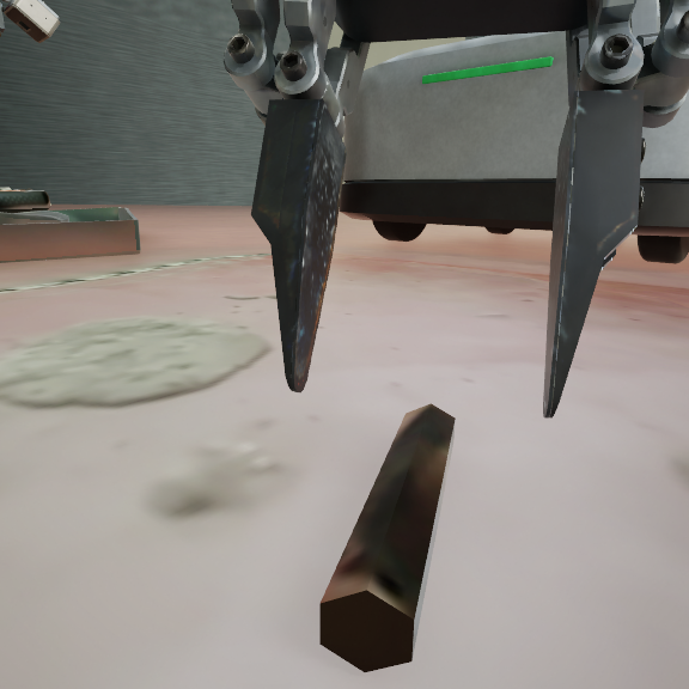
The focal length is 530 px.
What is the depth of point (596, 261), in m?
0.093
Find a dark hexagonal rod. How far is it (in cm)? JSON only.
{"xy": [392, 584], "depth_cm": 7.6}
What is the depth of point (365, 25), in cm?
12.8
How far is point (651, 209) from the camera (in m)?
0.516
